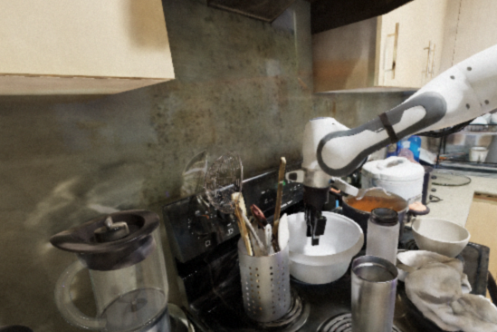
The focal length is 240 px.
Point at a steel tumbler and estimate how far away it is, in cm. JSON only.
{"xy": [367, 285], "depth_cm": 40.0}
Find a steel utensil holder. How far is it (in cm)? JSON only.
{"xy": [256, 311], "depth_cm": 54.7}
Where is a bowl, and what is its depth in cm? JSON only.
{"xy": [453, 238], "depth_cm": 77.5}
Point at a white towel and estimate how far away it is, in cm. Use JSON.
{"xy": [427, 286], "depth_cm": 56.4}
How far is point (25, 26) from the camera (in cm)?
22.9
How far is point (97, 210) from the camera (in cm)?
53.4
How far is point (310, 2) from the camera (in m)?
0.971
